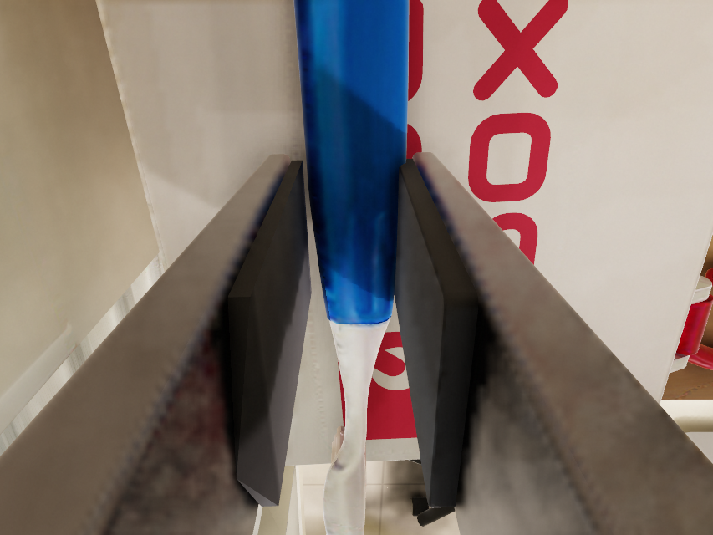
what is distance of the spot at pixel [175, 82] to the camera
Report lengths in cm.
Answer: 10.1
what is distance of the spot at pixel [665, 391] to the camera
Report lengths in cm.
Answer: 21.6
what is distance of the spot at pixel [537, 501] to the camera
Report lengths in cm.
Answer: 2.8
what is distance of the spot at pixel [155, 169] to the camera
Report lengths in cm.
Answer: 11.0
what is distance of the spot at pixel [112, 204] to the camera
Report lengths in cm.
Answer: 27.6
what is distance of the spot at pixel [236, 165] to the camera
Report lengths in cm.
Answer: 11.0
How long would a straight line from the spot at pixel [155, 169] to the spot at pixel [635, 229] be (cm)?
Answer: 11.8
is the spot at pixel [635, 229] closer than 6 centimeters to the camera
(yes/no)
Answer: no
